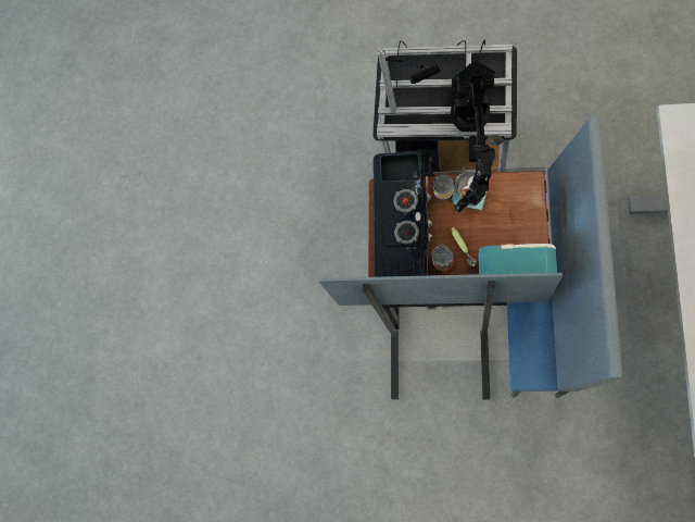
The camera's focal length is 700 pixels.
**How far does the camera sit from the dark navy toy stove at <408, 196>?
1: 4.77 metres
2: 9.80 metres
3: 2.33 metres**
3

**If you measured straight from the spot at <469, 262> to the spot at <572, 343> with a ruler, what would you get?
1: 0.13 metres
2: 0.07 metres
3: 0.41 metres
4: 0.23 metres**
3

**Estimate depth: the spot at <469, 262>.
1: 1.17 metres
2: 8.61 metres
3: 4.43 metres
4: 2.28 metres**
4

